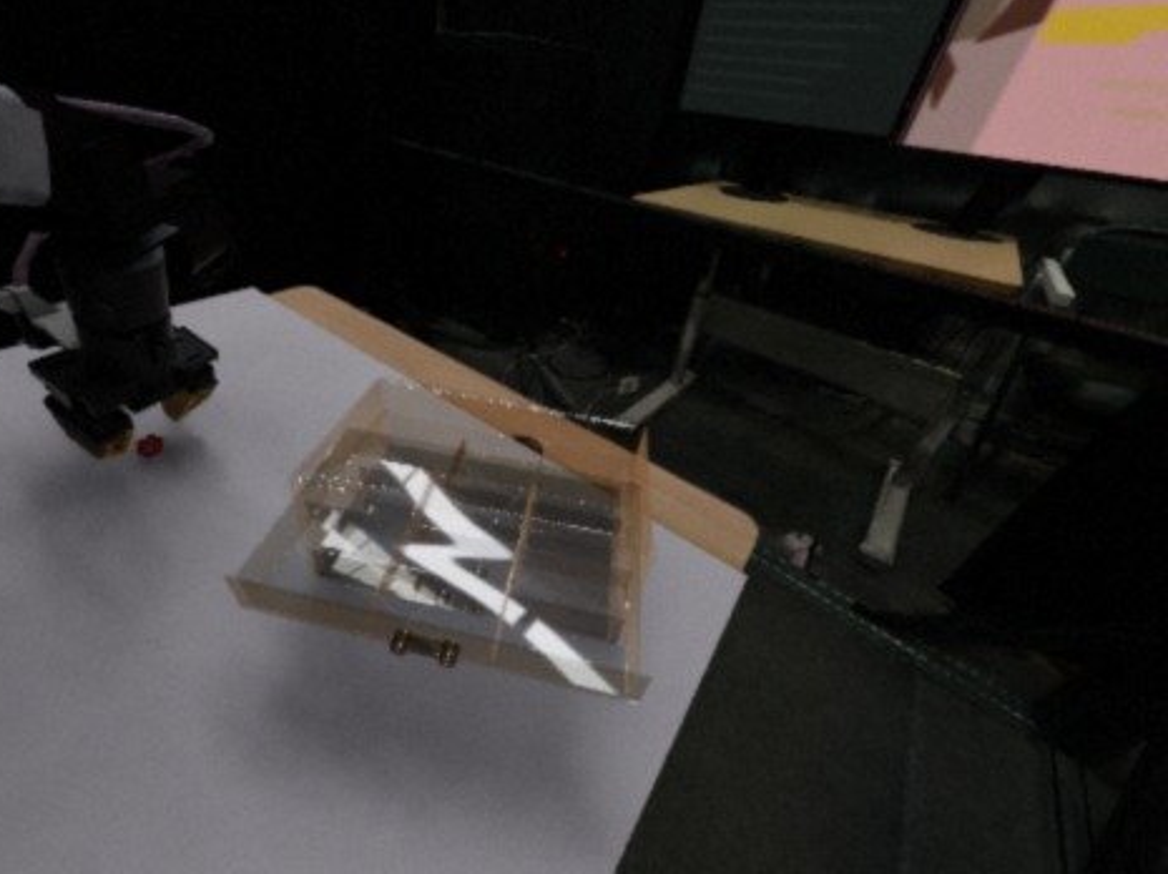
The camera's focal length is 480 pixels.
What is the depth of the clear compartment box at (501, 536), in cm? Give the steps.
True size ≈ 22.6 cm
Edges: (291, 497), (650, 565)
Apparent size = √((650 − 291)² + (565 − 497)²) = 365 px
Depth = focal length × true size ÷ apparent size = 480 × 22.6 ÷ 365 = 29.7 cm
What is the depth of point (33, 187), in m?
0.243
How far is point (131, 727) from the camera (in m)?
0.274
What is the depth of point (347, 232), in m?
2.030
